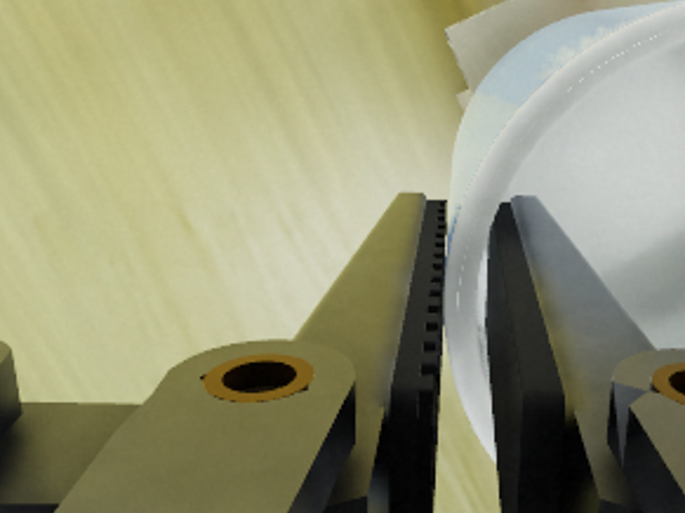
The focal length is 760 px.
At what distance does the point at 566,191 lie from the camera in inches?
6.95

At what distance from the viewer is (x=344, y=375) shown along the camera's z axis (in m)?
0.04

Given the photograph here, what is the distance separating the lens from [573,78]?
0.09m

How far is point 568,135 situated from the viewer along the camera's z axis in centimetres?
17.3

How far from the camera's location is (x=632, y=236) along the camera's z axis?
0.18m

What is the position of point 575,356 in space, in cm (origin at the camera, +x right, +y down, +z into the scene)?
(1.8, 0.8, 5.6)

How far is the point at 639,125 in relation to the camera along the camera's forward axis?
0.17 m

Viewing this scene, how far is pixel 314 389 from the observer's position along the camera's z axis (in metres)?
0.04

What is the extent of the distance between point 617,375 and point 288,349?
0.065 ft

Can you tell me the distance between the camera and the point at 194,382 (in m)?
0.04

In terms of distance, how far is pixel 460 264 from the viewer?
0.310ft

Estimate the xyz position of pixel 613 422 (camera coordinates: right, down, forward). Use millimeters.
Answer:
(16, 10, 42)

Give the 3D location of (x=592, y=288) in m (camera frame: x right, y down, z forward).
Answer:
(0.024, 0.003, 0.070)
